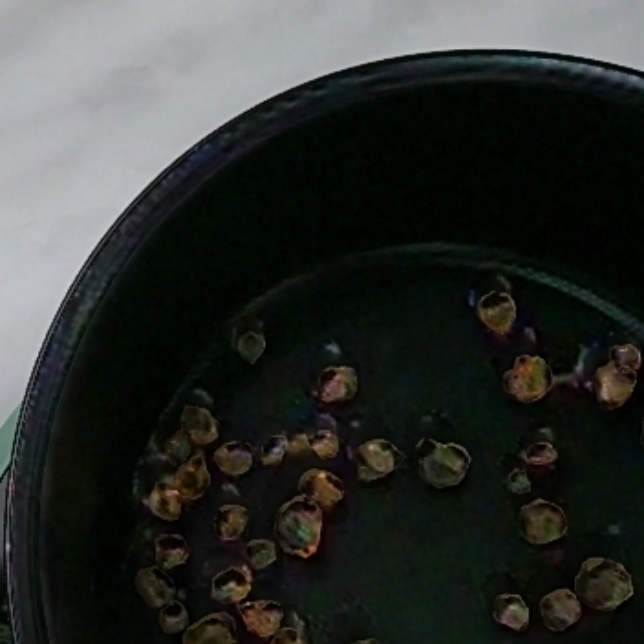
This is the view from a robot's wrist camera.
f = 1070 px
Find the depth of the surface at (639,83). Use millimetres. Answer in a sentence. Relative to the camera, the surface at (639,83) sits at a depth of 226 mm.
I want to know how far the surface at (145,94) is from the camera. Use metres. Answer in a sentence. From the viewpoint of this photo, the surface at (145,94) is 0.398 m away.
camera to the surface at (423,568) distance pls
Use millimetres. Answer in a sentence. Looking through the camera, the surface at (423,568) is about 267 mm away.
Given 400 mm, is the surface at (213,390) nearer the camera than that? yes
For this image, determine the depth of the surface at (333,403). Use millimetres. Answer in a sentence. The surface at (333,403) sits 277 mm from the camera.
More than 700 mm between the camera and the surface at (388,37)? no
